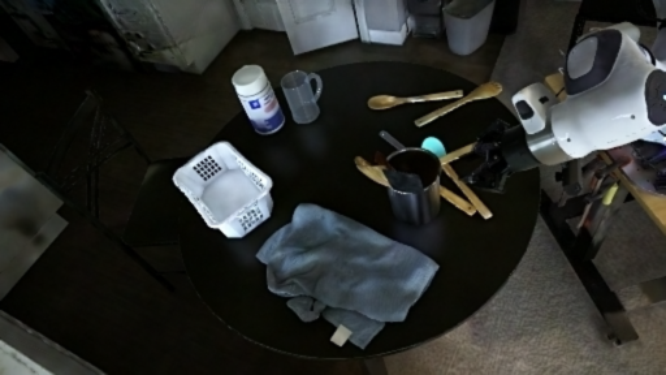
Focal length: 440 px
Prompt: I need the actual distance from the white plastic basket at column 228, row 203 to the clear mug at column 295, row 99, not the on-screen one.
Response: That's roughly 0.39 meters.

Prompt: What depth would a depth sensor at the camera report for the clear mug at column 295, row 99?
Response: About 1.40 meters.

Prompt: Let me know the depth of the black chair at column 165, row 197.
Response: I'd say 1.83 meters.

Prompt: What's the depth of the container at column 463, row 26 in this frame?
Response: 2.51 meters from the camera.

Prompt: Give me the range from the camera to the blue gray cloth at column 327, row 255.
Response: It's about 1.13 meters away.

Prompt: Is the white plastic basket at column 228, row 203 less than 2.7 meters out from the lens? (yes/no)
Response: Yes

